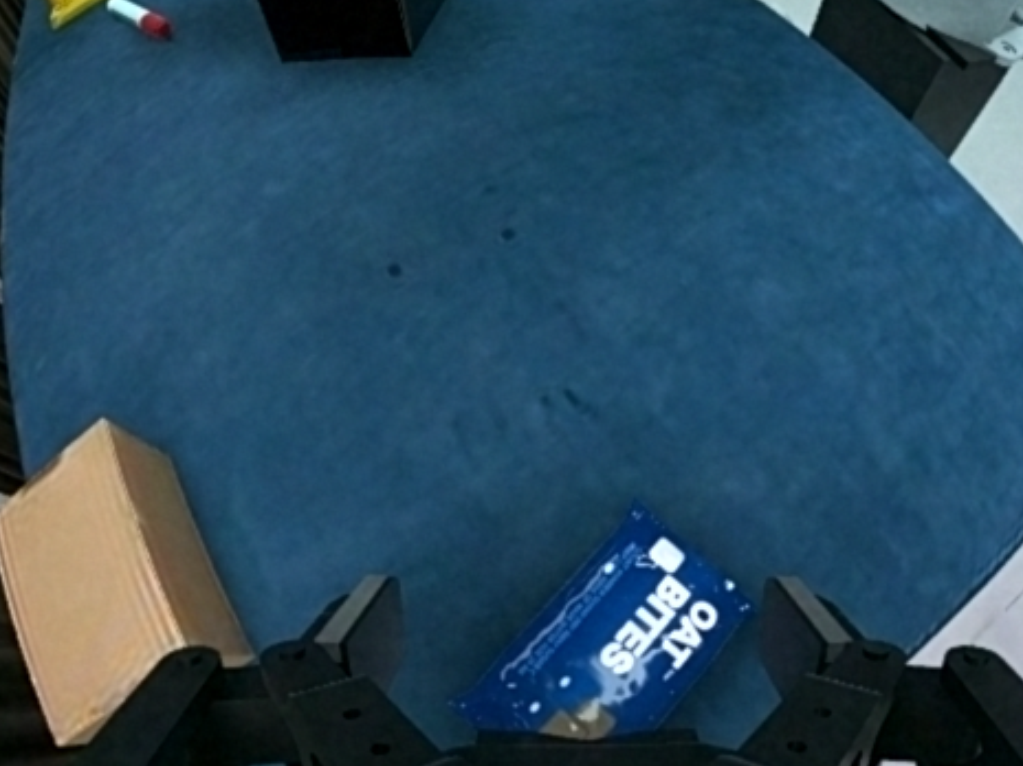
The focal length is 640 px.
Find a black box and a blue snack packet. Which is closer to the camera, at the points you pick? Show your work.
Black box: pixel (350, 1), depth ~ 30.5 cm
Blue snack packet: pixel (634, 599), depth ~ 23.8 cm
Compare the depths: 23.8 < 30.5
Closer to the camera: blue snack packet
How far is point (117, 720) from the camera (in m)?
0.069
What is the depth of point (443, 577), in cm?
26.2
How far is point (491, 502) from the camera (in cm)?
27.2
